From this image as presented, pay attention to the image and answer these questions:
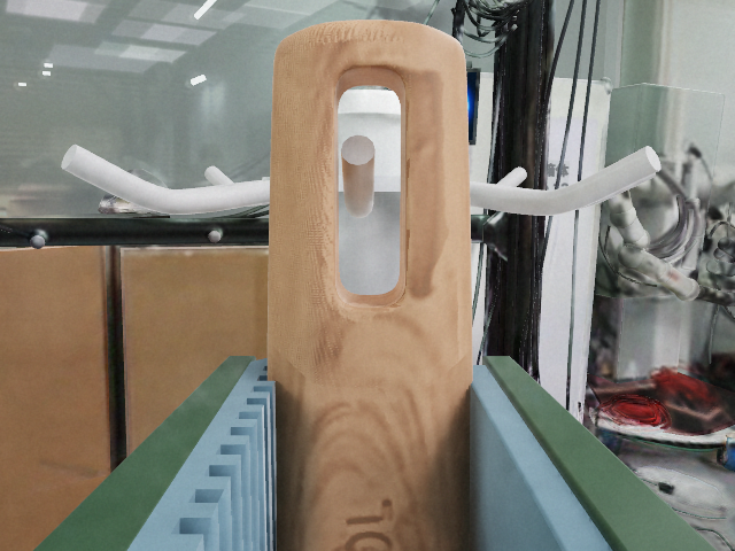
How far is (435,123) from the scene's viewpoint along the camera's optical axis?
6.8 centimetres

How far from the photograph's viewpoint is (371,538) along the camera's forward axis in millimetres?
68

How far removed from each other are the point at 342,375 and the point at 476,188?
0.168 feet

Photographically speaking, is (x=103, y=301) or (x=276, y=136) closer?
(x=276, y=136)

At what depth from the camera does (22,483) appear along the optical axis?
161.8 centimetres

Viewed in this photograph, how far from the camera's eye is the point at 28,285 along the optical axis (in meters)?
1.559

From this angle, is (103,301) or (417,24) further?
(103,301)

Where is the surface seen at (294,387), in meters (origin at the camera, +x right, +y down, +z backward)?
(-0.008, 0.012, -0.069)

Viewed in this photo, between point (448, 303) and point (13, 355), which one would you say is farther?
point (13, 355)

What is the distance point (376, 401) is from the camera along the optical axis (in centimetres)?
6.7

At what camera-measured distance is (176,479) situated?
0.154 ft

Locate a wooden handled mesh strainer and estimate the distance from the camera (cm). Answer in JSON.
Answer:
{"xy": [355, 354], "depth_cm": 6.7}

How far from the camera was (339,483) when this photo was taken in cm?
6.8

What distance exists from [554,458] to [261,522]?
2.9cm

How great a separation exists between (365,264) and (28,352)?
1.687 metres

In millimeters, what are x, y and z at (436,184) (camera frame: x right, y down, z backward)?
(7, -10, -68)

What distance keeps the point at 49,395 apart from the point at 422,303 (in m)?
1.771

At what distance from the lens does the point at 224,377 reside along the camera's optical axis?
0.237 feet
